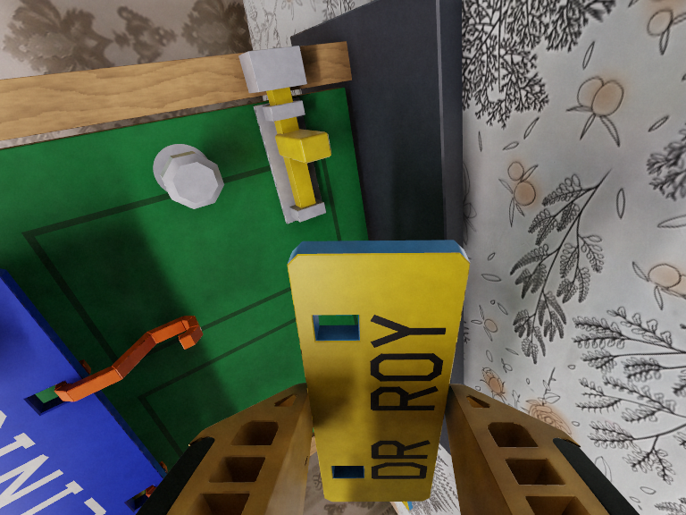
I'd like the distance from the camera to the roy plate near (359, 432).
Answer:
119 mm.
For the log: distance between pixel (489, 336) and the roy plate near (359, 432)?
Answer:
124 mm.
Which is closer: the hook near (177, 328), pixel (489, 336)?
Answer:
The hook near (177, 328).
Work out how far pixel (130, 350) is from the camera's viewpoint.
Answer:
152 mm.
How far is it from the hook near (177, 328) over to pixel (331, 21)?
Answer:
189 mm.
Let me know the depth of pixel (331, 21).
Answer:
198 mm.
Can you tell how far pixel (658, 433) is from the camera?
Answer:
135 mm.
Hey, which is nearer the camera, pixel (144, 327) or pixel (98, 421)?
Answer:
Pixel (98, 421).
